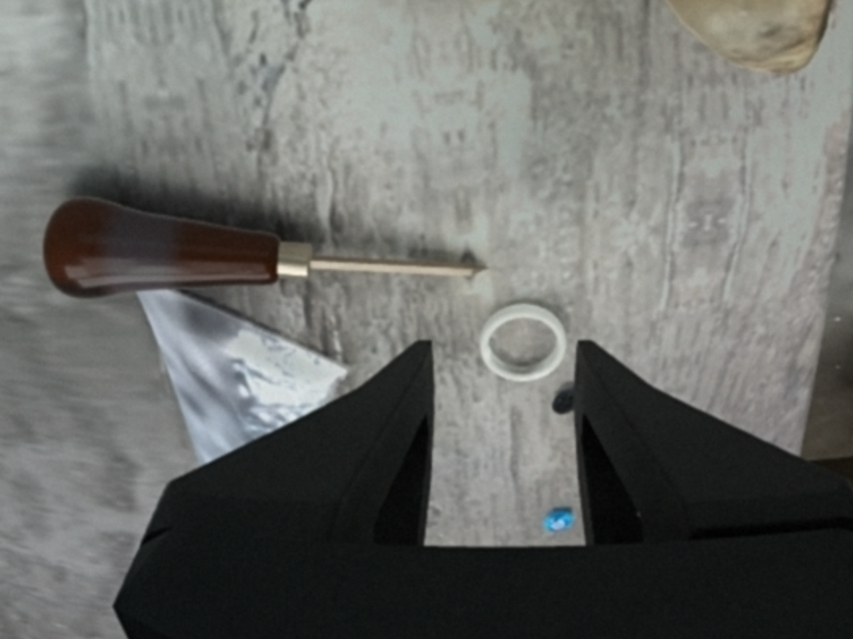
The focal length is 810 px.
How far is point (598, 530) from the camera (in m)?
0.124
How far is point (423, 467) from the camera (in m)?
0.132
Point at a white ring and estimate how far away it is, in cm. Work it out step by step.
Position in the image: (492, 362)
Edge pixels: (479, 342), (566, 342)
Apparent size = 566 - 479 = 87 px
Actual size ≈ 2.1 cm
Distance from the camera = focal length · actual size / apparent size = 810 · 2.1 / 87 = 19.6 cm
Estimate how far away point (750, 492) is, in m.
0.074
